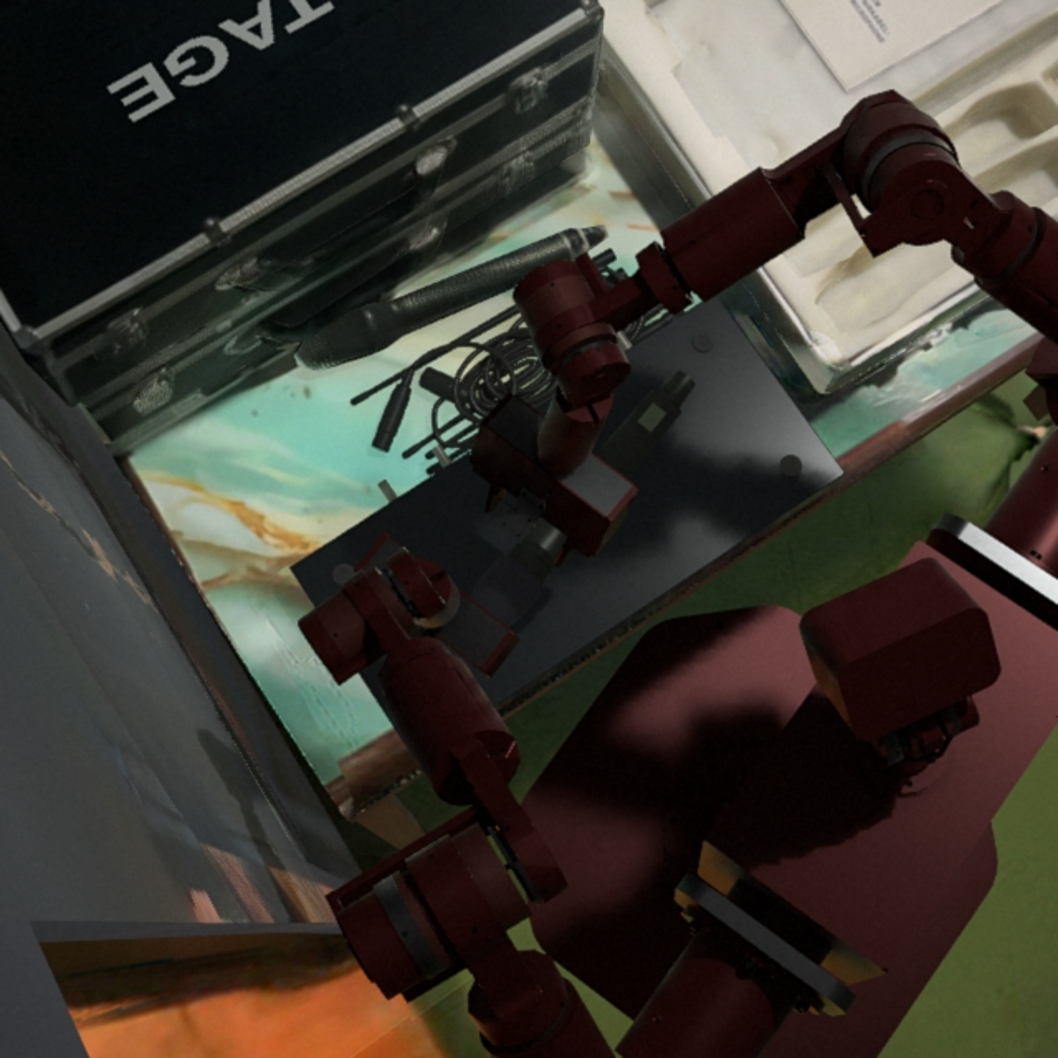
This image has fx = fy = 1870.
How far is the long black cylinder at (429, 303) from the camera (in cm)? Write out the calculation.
True span ≈ 34.2 cm
Edge pixels: (296, 361), (606, 228)
Span in pixels = √((606 - 296)² + (361 - 228)²) = 337 px
Distance from the camera = focal length × true span / span in pixels = 1870 × 34.2 / 337 = 189.8 cm
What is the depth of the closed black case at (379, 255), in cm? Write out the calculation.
True span ≈ 56.9 cm
Edge pixels: (99, 427), (591, 127)
Span in pixels = √((591 - 99)² + (427 - 127)²) = 576 px
Distance from the camera = focal length × true span / span in pixels = 1870 × 56.9 / 576 = 184.7 cm
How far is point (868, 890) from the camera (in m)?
1.372
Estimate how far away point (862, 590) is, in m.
1.260
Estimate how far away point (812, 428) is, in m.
1.828
